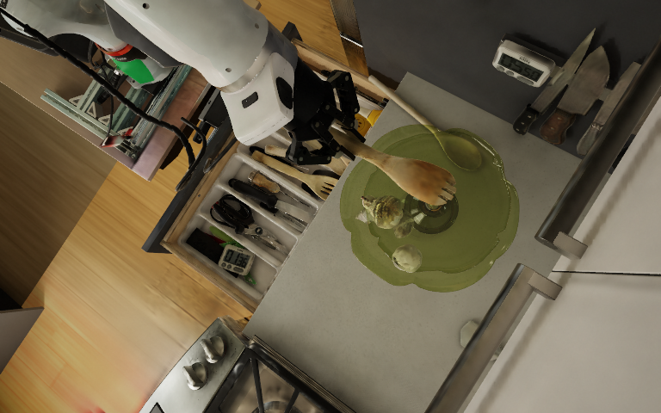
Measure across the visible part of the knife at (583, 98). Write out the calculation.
Real span ≈ 4.6 cm
Endpoints: (567, 88), (593, 105)
Apparent span = √((593 - 567)² + (105 - 88)²) = 31 px
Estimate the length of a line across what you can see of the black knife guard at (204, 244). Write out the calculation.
Real span ≈ 10.1 cm
Endpoints: (191, 234), (221, 256)
Apparent span = √((221 - 191)² + (256 - 234)²) = 37 px
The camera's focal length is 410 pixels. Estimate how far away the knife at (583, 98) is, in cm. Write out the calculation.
Depth = focal length × real span / apparent span = 410 × 4.6 / 31 = 60.8 cm
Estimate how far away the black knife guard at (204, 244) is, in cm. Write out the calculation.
Depth = focal length × real span / apparent span = 410 × 10.1 / 37 = 111.9 cm
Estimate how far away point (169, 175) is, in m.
1.993
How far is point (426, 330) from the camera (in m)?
0.802
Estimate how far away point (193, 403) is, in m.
0.847
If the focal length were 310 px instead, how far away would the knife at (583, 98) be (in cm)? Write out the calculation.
Depth = focal length × real span / apparent span = 310 × 4.6 / 31 = 46.0 cm
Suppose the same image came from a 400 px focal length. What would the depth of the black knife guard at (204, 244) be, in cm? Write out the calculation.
Depth = focal length × real span / apparent span = 400 × 10.1 / 37 = 109.2 cm
